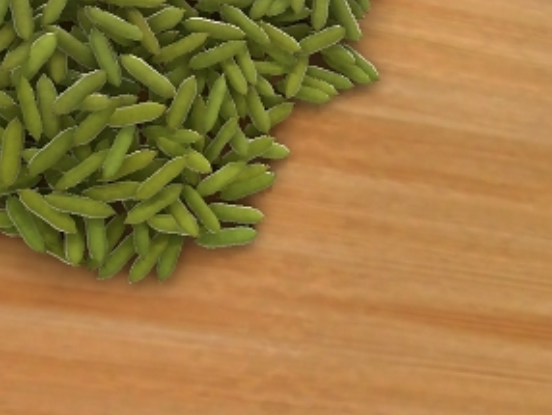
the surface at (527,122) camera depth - 41.7cm
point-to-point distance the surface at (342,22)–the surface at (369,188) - 13.6cm
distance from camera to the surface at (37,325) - 37.7cm
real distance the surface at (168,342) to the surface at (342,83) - 24.2cm
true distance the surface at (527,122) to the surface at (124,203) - 34.2cm
